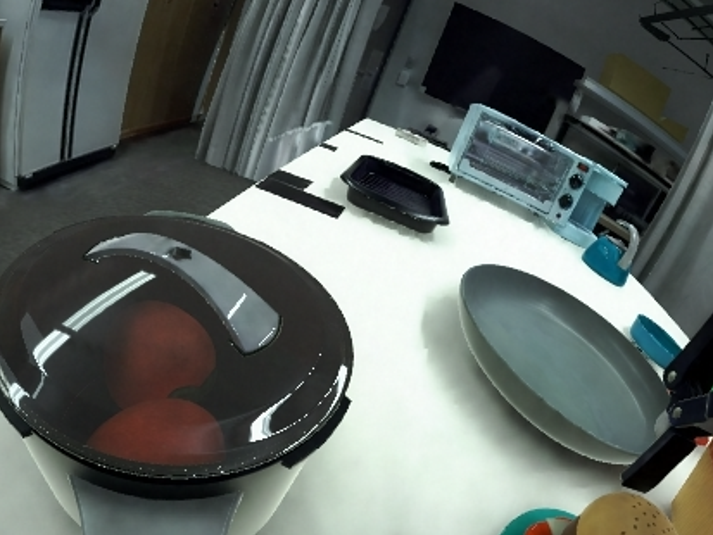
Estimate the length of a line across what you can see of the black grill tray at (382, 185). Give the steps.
Real size: about 15.0 cm
Opposite edges: (343, 171), (448, 215)
Size in the image = sqrt((448 - 343)^2 + (215 - 171)^2) = 114 px
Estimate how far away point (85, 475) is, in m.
0.062
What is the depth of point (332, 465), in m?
0.171
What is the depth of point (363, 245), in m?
0.397
